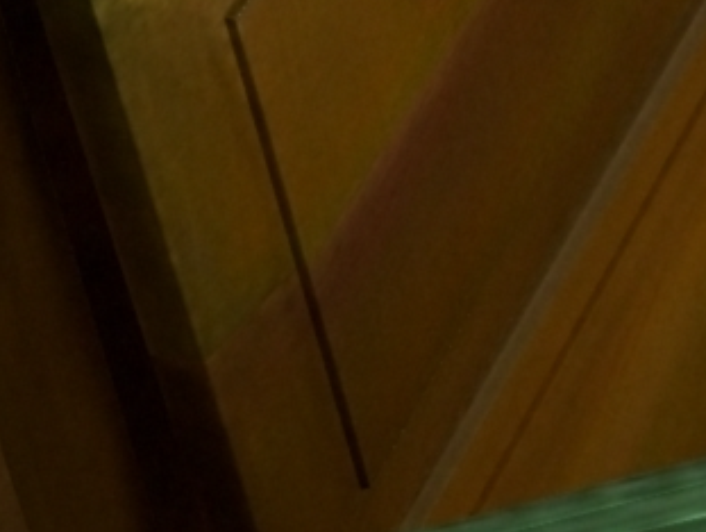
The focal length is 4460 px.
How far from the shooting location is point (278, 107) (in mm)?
716

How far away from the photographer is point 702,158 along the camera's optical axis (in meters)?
0.951

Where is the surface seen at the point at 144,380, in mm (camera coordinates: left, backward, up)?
(35, -760, -19)

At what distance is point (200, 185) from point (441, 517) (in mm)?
173

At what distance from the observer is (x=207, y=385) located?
28.50 inches

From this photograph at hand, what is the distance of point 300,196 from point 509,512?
0.774ft

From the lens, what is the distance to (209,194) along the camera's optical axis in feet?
2.326

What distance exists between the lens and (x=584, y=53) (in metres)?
0.825

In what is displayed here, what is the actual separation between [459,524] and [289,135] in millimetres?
231

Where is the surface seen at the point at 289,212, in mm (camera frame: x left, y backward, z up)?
(10, -726, 9)

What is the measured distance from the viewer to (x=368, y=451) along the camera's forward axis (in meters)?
0.764

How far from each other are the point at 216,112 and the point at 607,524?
224 millimetres

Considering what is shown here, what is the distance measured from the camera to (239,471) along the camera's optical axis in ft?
2.417

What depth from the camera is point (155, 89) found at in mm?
690

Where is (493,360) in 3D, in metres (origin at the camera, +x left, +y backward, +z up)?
(-0.026, -0.839, -0.018)

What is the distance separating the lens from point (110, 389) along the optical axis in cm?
74.1

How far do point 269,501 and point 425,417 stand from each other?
0.055 m

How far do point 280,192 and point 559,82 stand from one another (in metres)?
0.108
